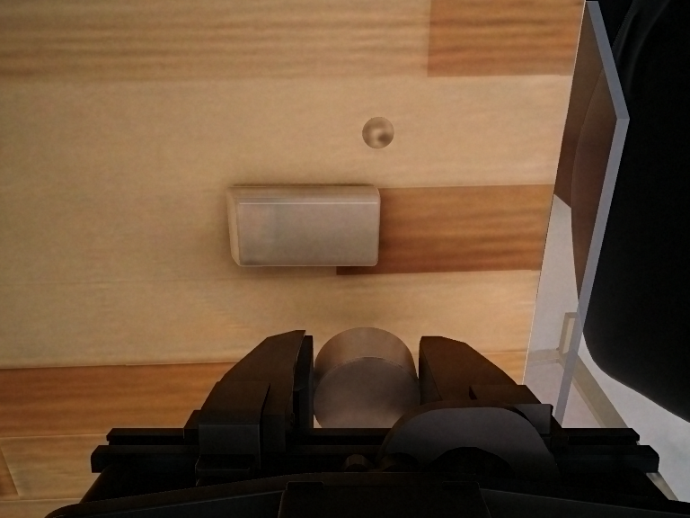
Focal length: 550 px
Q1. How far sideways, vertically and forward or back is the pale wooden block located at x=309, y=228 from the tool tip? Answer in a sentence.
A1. Head 0.015 m left, 0.034 m up and 0.017 m forward.

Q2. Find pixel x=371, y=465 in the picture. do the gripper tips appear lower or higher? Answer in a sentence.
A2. In the picture, the gripper tips appear higher than pixel x=371, y=465.

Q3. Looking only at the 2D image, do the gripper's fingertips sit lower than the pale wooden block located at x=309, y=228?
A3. Yes.

